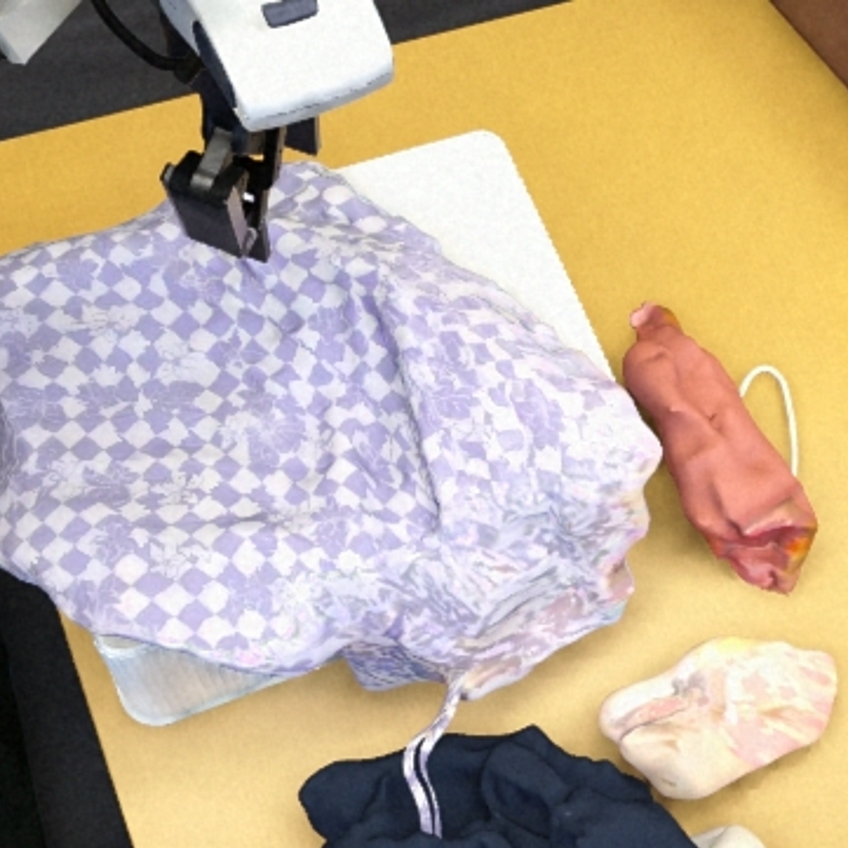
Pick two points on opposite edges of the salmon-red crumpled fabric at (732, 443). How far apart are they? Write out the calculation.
True size ~ 23.3 cm
Edge pixels: (676, 317), (796, 584)
Size in pixels = sqrt((796 - 676)**2 + (584 - 317)**2) = 293 px
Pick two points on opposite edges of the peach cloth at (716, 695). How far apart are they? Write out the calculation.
True size ~ 9.5 cm
Edge pixels: (692, 648), (754, 770)
Size in pixels = sqrt((754 - 692)**2 + (770 - 648)**2) = 137 px
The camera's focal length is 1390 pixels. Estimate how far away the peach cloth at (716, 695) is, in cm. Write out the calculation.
Distance = focal length * true size / size in pixels = 1390 * 9.5 / 137 = 96.4 cm
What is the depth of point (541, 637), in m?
0.941
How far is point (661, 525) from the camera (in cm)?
105.9
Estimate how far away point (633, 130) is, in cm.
116.3
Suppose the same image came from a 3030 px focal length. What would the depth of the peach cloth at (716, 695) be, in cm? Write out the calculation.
Distance = focal length * true size / size in pixels = 3030 * 9.5 / 137 = 210.1 cm
